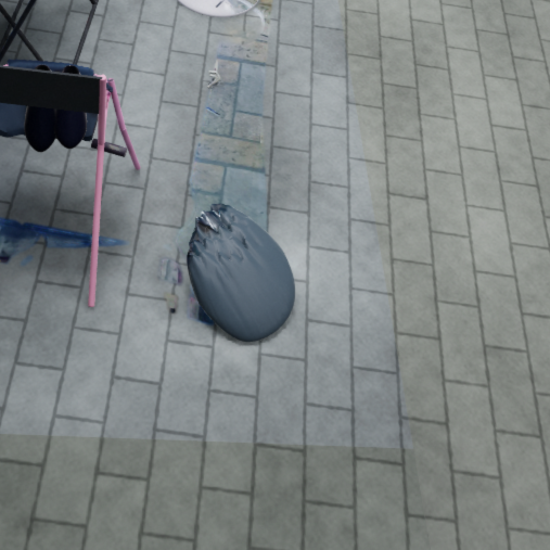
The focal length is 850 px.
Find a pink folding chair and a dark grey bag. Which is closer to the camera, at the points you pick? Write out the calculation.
Pink folding chair: pixel (9, 85), depth ≈ 203.8 cm
Dark grey bag: pixel (240, 278), depth ≈ 235.4 cm
Depths: 203.8 < 235.4
Answer: pink folding chair
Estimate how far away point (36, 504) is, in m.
2.01
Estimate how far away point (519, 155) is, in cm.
291.2
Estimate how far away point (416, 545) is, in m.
2.06
